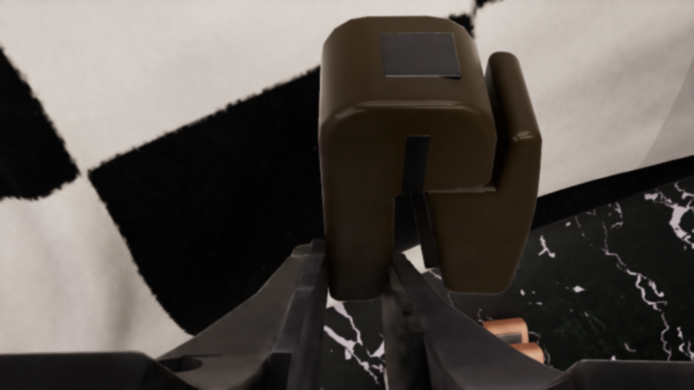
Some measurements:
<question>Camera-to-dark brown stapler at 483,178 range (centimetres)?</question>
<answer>10.7</answer>
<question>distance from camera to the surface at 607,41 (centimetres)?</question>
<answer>20.2</answer>
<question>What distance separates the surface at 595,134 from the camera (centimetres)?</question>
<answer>23.6</answer>
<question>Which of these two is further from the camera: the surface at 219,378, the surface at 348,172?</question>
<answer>surface at 348,172</answer>
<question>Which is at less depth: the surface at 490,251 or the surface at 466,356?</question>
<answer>surface at 466,356</answer>
